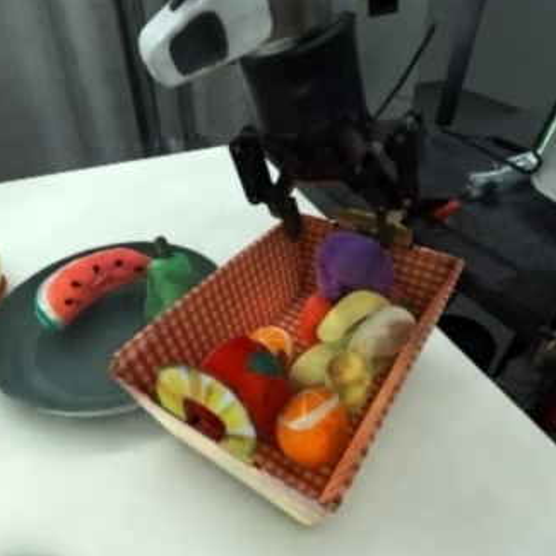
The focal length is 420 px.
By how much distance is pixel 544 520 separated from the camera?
303 mm

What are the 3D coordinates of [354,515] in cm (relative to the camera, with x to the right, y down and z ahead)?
(5.5, 17.7, 30.1)

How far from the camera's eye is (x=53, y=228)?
0.614m

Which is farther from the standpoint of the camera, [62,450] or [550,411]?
[550,411]

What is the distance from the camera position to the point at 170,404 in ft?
0.844

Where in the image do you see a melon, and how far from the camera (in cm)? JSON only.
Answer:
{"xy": [59, 289], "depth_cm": 39.8}

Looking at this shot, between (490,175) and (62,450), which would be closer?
(62,450)

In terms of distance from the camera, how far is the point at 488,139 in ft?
2.544

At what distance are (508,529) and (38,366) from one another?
42.6 centimetres

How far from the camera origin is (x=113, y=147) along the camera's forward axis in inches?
47.89

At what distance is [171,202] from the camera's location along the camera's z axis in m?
0.678

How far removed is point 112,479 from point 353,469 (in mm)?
205

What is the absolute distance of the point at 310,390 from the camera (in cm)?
31.8

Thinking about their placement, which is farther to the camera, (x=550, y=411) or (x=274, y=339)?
(x=550, y=411)

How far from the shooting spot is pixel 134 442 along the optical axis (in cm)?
34.2

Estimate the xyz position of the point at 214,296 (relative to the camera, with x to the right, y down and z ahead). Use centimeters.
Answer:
(-5.8, 1.9, 36.2)

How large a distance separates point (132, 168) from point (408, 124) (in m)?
0.639

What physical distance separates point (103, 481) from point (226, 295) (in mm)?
183
